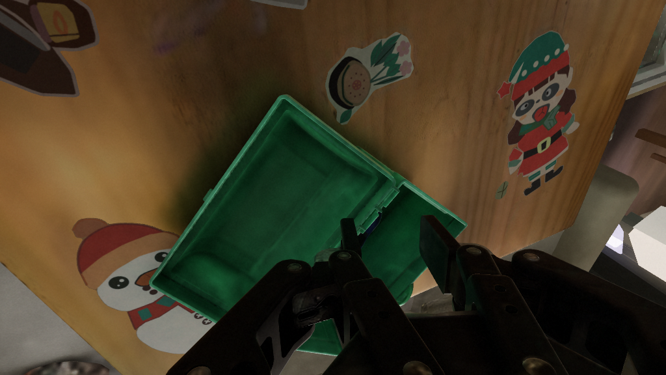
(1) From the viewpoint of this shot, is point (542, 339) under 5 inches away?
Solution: yes
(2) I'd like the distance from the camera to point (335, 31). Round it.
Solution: roughly 7 inches
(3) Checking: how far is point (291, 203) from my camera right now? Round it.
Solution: roughly 9 inches
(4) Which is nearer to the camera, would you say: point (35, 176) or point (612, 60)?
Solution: point (35, 176)
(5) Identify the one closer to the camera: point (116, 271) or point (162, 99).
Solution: point (162, 99)
